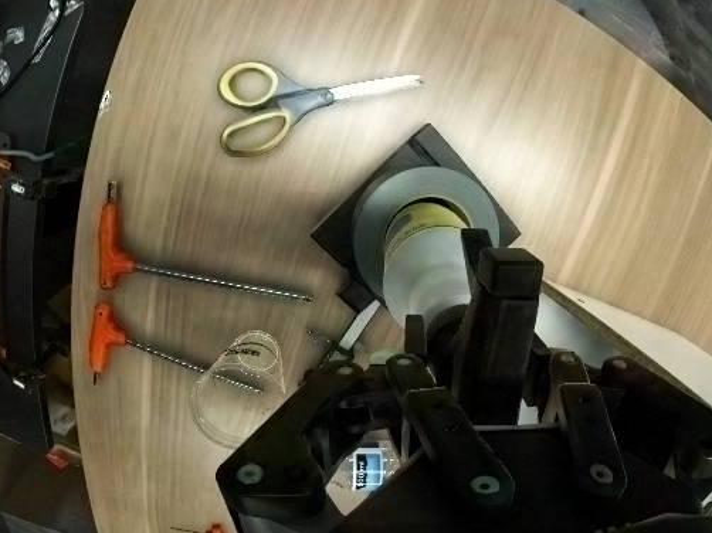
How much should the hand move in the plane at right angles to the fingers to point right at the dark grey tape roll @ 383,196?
3.7 cm to the left, 3.8 cm up
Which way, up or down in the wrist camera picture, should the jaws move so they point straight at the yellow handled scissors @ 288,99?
up
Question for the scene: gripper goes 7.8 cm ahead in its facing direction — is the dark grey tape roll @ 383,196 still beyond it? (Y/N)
Y
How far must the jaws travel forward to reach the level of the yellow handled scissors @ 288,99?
21.9 cm
